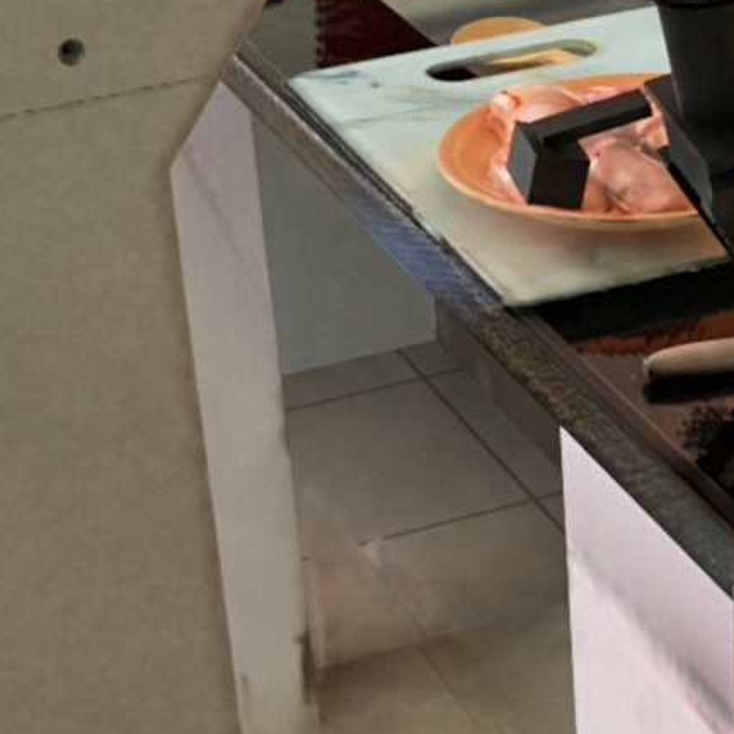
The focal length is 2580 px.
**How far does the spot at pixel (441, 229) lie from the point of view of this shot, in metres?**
1.27 m

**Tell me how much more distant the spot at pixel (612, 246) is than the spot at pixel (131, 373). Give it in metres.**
0.45 m

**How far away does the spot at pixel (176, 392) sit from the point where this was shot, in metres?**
0.79 m

